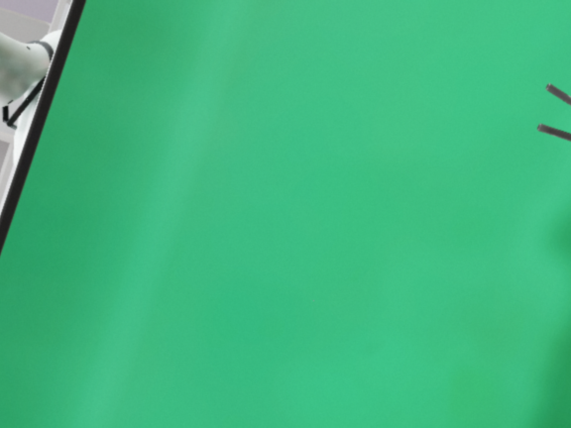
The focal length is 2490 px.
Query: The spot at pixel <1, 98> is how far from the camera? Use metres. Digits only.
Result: 3.83
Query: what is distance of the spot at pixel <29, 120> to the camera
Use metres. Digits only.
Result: 3.90
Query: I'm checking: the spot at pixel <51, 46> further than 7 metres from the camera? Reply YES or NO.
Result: NO
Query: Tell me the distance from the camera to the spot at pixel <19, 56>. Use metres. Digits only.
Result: 3.82
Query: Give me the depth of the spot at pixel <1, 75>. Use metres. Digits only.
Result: 3.80
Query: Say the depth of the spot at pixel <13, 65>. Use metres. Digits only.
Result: 3.81
